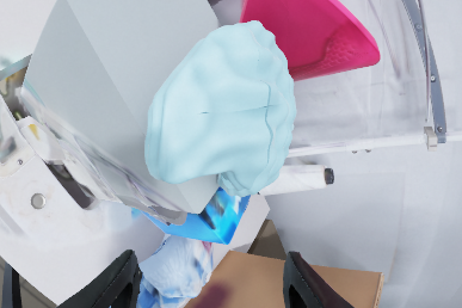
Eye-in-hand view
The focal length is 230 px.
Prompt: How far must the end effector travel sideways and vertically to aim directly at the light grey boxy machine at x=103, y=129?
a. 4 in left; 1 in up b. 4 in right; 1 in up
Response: a

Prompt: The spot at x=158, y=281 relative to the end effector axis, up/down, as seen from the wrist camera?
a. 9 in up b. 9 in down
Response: b

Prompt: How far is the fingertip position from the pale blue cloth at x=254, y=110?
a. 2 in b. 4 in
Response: b

